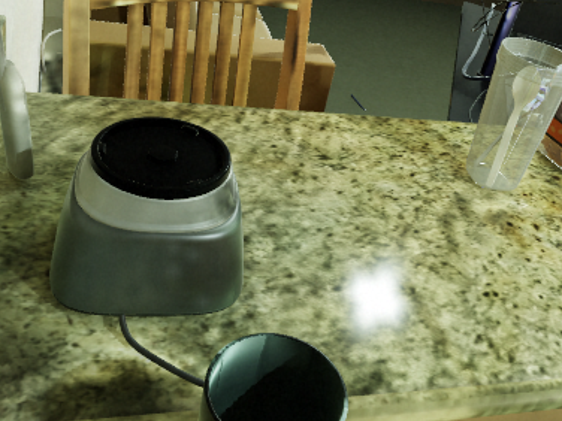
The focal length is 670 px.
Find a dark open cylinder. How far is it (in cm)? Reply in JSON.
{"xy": [272, 417], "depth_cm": 48.5}
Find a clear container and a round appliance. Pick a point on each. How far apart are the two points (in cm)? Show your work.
Clear container: at (514, 130), depth ~ 83.7 cm
Round appliance: at (175, 217), depth ~ 54.2 cm
Difference in the image plane ~ 36.2 cm
Depth difference = 83.7 - 54.2 = 29.5 cm
Straight-line distance = sqrt(difference in the image plane**2 + depth difference**2) = sqrt(36.2**2 + 29.5**2) = 46.7 cm
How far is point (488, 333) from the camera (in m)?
0.65
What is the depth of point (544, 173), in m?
0.97
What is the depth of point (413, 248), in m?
0.74
